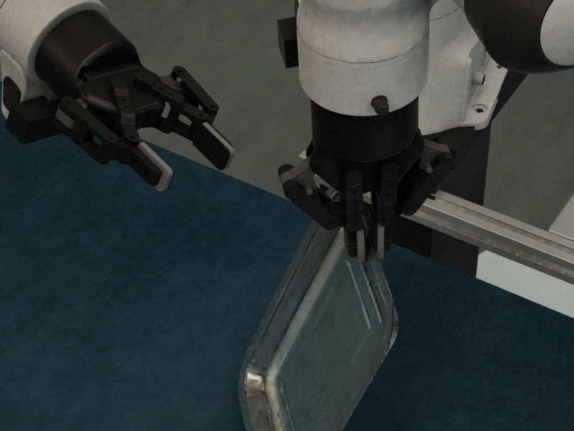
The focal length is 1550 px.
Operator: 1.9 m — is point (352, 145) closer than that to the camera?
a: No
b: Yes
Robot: b
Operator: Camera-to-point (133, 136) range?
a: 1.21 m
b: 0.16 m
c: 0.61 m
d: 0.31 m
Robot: a
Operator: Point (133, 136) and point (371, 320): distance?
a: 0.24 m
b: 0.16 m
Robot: a
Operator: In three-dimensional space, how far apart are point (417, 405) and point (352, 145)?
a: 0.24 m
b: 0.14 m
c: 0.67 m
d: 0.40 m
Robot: d
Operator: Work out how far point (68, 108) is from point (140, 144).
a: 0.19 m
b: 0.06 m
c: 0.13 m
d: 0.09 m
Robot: b
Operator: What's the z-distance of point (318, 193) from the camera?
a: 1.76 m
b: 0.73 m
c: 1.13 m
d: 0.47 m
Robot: c
